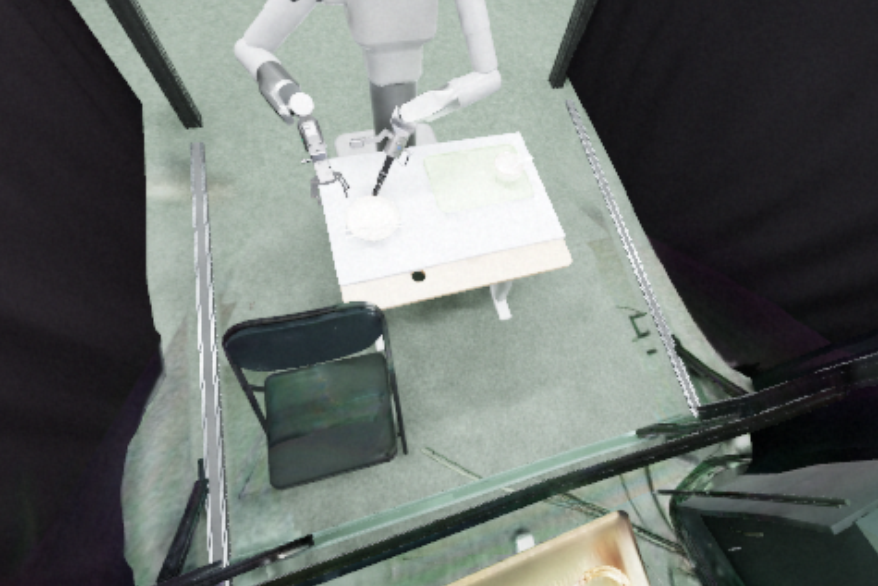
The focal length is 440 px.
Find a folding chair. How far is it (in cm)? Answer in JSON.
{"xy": [328, 433], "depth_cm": 138.3}
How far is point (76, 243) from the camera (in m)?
1.416
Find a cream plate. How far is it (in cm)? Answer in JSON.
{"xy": [379, 206], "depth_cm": 152.7}
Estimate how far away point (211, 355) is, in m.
1.796
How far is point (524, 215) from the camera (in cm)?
161.9
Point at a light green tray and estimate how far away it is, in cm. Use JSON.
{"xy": [472, 172], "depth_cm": 165.9}
